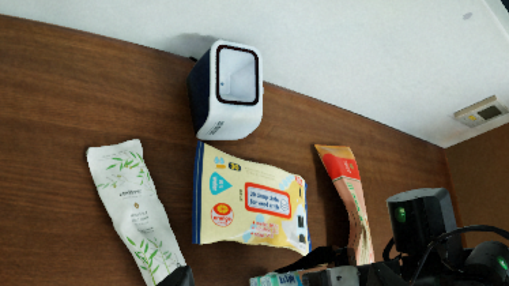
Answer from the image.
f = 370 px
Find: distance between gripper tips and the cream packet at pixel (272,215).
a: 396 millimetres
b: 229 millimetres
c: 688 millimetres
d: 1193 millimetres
a
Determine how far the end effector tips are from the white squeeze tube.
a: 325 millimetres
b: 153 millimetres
a
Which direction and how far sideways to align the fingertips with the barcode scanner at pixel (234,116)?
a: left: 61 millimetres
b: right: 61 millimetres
a
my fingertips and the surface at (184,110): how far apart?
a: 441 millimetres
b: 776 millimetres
a
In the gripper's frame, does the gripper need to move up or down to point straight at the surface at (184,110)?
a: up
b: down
b
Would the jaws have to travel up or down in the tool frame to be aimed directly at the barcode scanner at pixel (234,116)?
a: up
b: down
b
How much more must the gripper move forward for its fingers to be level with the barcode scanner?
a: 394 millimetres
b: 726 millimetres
a
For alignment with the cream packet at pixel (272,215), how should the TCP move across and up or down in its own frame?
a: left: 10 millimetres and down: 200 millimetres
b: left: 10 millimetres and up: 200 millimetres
a
